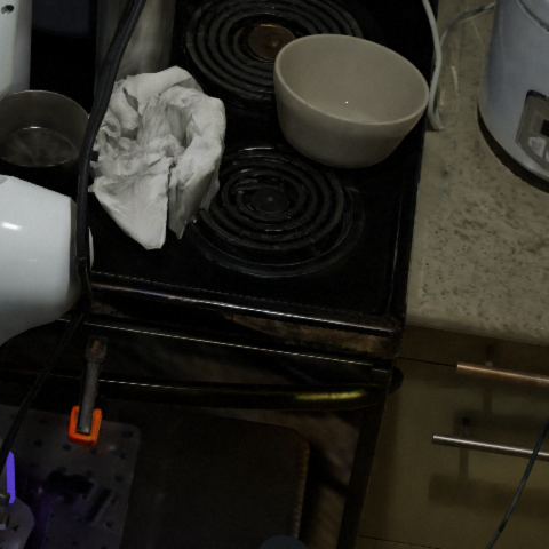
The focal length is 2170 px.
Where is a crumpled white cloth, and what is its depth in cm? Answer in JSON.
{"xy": [176, 122], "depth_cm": 210.1}
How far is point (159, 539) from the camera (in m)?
1.902
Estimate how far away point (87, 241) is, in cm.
155.2
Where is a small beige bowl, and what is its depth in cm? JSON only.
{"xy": [336, 112], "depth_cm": 221.5}
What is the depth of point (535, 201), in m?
2.221
